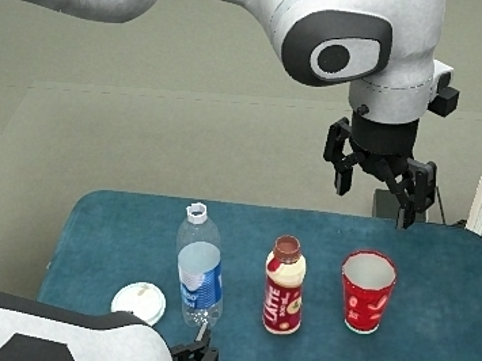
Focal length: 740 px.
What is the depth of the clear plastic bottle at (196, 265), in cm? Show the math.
True size ≈ 6.0 cm
Edges: (177, 266), (221, 265)
Size in pixels = √((221 − 177)² + (266 − 265)²) = 44 px
Distance from the camera = focal length × true size ÷ size in pixels = 740 × 6.0 ÷ 44 = 100.9 cm
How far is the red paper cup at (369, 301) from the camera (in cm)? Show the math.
True size ≈ 12.2 cm
Edges: (369, 251), (369, 333)
Size in pixels = 333 − 251 = 82 px
Distance from the camera = focal length × true size ÷ size in pixels = 740 × 12.2 ÷ 82 = 110.1 cm
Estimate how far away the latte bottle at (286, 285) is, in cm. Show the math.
True size ≈ 4.9 cm
Edges: (266, 284), (301, 286)
Size in pixels = √((301 − 266)² + (286 − 284)²) = 35 px
Distance from the camera = focal length × true size ÷ size in pixels = 740 × 4.9 ÷ 35 = 103.6 cm
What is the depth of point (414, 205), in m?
0.85
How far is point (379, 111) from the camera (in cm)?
79.0
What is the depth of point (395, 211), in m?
2.15
